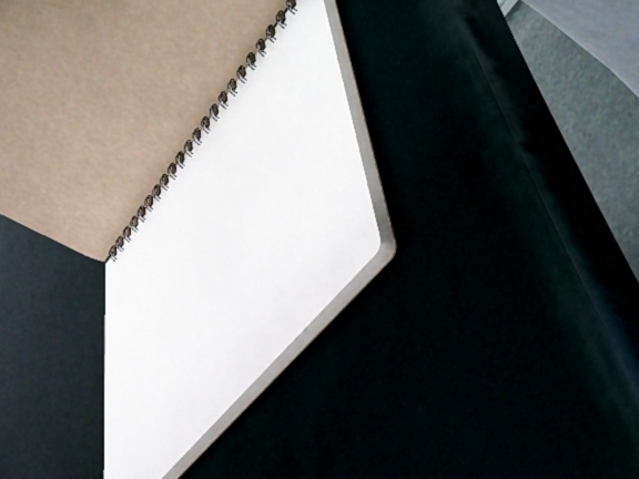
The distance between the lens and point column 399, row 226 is 0.35 m.
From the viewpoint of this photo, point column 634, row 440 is 0.24 m away.
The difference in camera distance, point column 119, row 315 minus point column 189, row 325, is 0.07 m.
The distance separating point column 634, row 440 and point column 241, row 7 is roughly 0.28 m.
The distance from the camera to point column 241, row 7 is 0.46 m.
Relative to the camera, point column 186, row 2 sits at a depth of 0.46 m.
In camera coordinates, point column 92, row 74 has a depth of 0.49 m.
